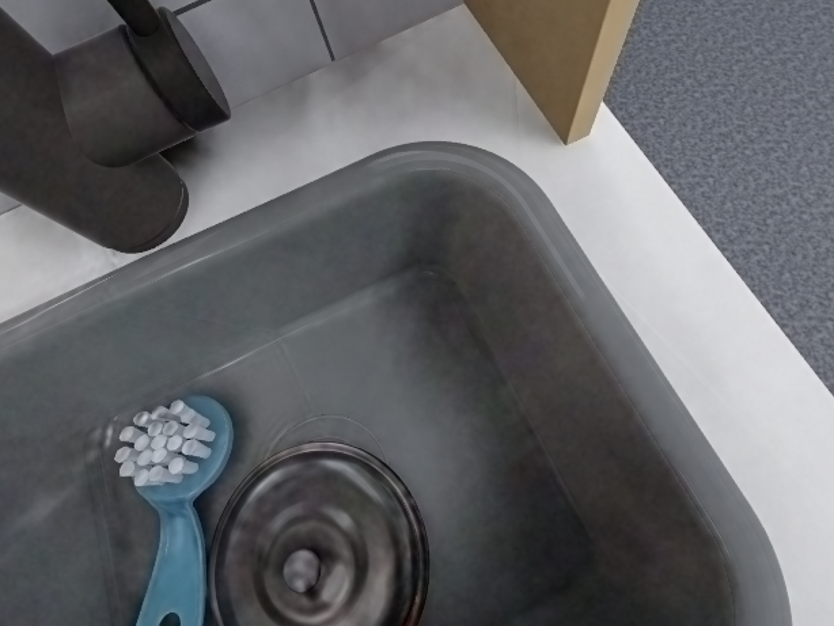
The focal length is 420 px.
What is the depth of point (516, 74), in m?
0.148
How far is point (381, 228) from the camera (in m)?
0.160
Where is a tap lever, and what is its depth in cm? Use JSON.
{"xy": [169, 64], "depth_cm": 10.4}
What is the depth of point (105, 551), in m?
0.177
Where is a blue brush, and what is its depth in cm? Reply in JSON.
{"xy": [156, 459], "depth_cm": 16.1}
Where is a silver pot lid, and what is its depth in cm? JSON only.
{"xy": [337, 556], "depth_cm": 16.1}
